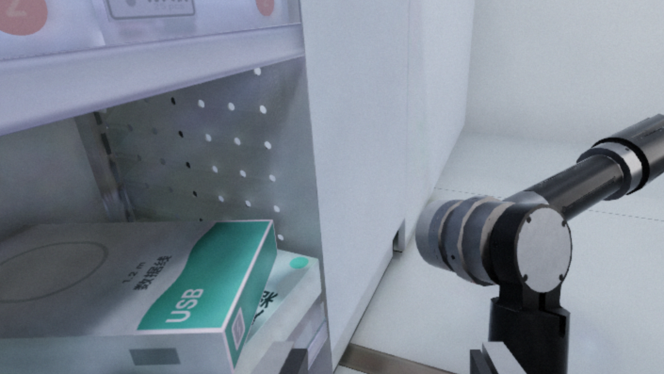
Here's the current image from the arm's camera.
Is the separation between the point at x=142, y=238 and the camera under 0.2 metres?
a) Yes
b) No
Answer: b)
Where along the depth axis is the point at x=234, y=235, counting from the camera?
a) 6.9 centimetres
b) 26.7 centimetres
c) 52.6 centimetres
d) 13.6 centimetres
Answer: b)
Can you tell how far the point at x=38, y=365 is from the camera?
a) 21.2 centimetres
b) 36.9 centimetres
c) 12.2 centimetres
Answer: a)
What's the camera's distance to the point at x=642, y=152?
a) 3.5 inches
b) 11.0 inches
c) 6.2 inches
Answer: b)
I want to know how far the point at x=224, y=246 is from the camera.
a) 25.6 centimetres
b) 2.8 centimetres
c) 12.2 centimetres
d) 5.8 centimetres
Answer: a)
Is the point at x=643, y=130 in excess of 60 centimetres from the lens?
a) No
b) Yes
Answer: a)
